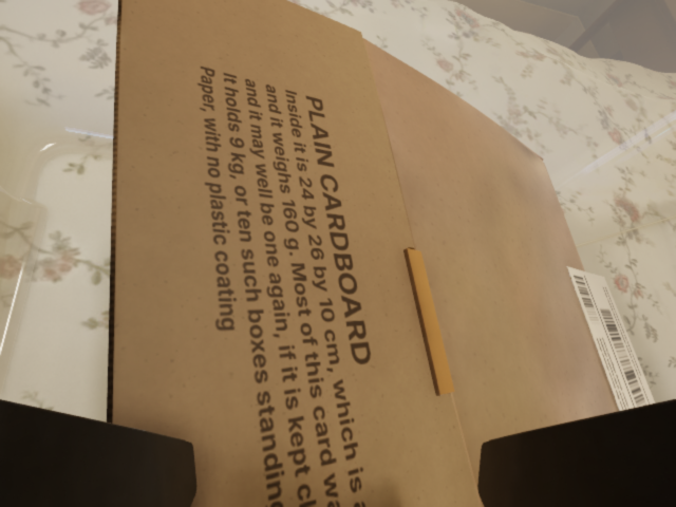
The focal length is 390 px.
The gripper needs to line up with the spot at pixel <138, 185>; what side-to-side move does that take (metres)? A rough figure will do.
0.05 metres left
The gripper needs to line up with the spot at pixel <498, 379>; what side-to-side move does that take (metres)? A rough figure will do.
0.06 metres right
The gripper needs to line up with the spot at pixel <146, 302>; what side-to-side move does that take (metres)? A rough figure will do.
0.04 metres left
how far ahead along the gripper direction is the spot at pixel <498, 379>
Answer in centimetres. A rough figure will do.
approximately 7 centimetres
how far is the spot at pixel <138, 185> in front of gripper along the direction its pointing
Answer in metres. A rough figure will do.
approximately 0.03 metres
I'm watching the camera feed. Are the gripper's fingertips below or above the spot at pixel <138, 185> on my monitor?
below
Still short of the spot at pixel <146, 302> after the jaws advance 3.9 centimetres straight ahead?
no
